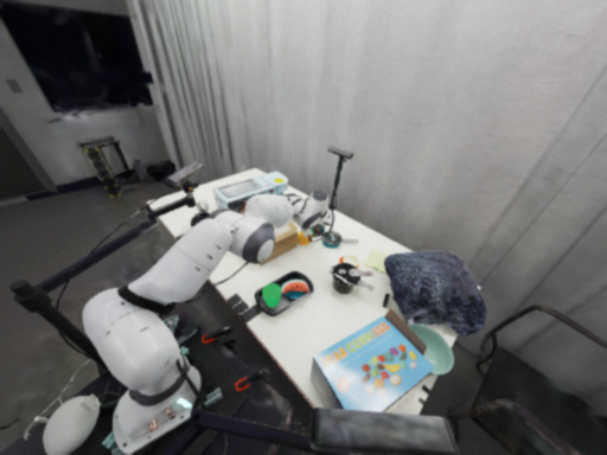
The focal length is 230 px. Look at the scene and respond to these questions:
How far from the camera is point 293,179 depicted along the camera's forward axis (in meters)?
2.18

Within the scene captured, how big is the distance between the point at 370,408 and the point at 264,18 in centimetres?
226.7

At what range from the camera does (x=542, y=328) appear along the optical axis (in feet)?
4.04

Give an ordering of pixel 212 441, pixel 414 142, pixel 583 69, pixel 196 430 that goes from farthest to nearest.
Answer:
pixel 414 142
pixel 583 69
pixel 212 441
pixel 196 430

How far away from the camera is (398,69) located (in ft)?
3.88

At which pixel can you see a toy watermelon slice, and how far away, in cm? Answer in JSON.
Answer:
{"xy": [300, 287], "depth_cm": 100.7}

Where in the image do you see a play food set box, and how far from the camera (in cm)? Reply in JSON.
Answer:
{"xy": [362, 380], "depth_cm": 61.0}

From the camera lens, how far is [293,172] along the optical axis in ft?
7.00

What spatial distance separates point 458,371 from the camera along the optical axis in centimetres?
151.0

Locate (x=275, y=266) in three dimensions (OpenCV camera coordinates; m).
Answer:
(-0.141, 0.194, 1.159)

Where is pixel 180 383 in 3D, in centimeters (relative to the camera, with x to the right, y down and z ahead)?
(-32.3, 41.1, 60.5)

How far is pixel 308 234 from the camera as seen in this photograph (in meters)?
1.07

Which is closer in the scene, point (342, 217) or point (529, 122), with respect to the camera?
point (529, 122)

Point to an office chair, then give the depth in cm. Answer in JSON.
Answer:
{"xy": [555, 414], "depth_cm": 102.7}

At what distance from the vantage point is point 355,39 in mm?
1271

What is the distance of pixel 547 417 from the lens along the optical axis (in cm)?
101.6

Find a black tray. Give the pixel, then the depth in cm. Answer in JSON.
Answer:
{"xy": [260, 299], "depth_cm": 97.4}

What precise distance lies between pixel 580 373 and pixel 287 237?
5.558 feet

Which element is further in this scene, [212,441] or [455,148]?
[455,148]

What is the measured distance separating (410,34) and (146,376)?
1579 millimetres

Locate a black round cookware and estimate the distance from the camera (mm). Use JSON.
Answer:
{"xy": [347, 275], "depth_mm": 1000}

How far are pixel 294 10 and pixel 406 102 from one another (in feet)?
3.14
